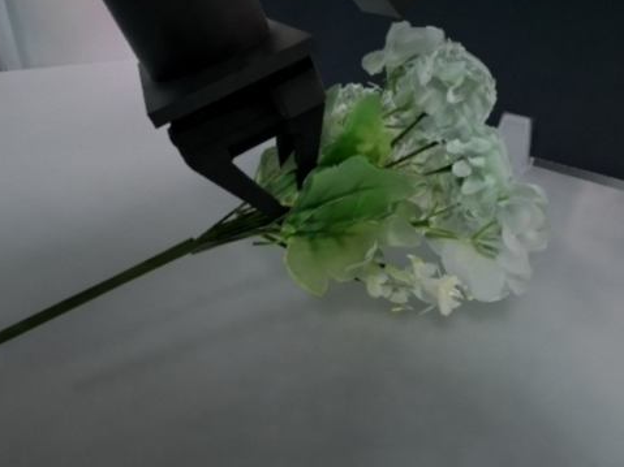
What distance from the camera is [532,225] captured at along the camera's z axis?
8.86 inches

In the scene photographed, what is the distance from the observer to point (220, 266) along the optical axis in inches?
13.15

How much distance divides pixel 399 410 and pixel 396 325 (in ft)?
0.20

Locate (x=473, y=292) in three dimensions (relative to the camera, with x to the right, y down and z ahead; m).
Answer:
(0.087, 0.031, 0.244)

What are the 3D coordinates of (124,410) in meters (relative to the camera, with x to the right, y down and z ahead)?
(-0.088, 0.083, 0.228)

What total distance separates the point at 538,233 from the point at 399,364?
0.10 meters

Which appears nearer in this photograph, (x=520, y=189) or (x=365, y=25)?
(x=520, y=189)

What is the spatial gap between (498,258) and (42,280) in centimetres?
28.6

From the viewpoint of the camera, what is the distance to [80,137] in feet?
1.87

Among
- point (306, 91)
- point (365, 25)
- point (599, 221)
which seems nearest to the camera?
point (306, 91)

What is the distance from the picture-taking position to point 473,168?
0.21 m

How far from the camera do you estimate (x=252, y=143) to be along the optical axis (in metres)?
0.21

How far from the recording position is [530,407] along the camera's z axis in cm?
22.7

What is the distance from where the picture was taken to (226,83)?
16.4 centimetres

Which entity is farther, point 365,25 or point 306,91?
point 365,25

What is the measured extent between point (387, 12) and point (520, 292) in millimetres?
151

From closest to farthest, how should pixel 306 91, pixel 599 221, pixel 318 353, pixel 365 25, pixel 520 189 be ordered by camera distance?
pixel 306 91 < pixel 520 189 < pixel 318 353 < pixel 599 221 < pixel 365 25

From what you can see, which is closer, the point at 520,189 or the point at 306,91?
the point at 306,91

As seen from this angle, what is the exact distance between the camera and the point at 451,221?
281 mm

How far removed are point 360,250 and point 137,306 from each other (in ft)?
0.49

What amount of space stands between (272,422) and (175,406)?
48 mm

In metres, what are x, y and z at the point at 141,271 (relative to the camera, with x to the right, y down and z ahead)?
(-0.083, 0.018, 0.235)

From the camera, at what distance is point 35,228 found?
1.239 feet
